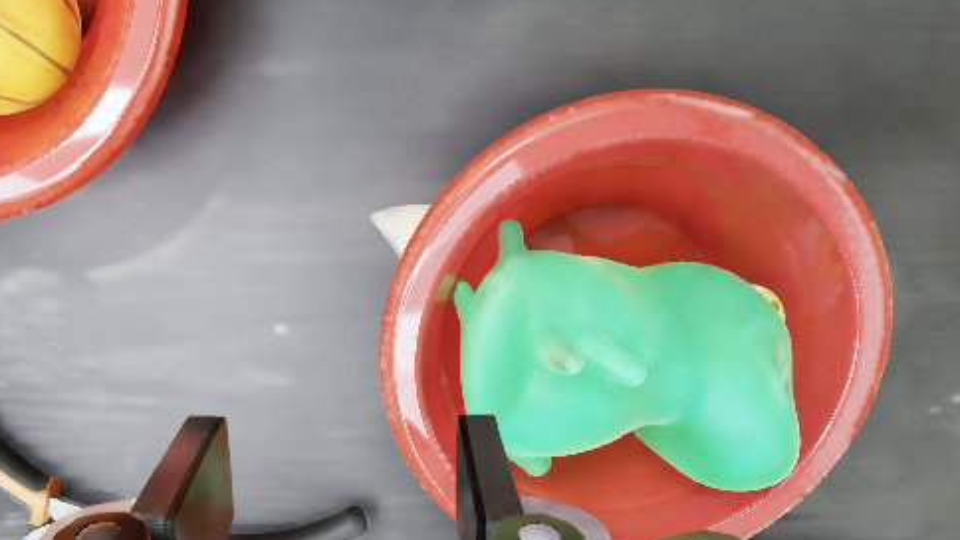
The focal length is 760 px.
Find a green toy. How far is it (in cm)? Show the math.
Pixel: (719, 348)
Endpoints: (460, 343), (791, 368)
Apparent span = √((791 - 460)² + (368 - 343)²) = 332 px
Actual span ≈ 10.9 cm
Distance = focal length · actual span / apparent span = 760 · 10.9 / 332 = 25.0 cm
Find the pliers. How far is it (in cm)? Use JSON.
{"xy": [30, 491], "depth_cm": 32.3}
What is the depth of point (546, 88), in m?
0.281
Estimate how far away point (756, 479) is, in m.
0.258
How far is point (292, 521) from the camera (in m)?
0.346
